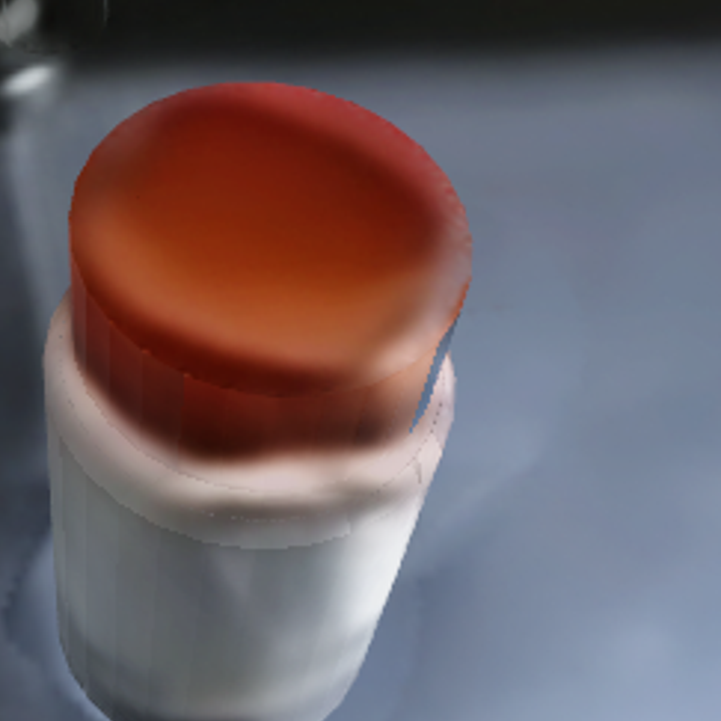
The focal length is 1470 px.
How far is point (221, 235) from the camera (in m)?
0.136
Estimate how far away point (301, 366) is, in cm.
13.0
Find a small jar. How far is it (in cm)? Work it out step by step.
Position in the image: (170, 663)
Endpoints: (50, 506), (397, 568)
Size in the image = sqrt((397 - 50)^2 + (568 - 506)^2) = 352 px
Real size ≈ 3.9 cm
Distance = focal length * real size / size in the image = 1470 * 3.9 / 352 = 16.3 cm
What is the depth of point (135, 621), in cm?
16.7
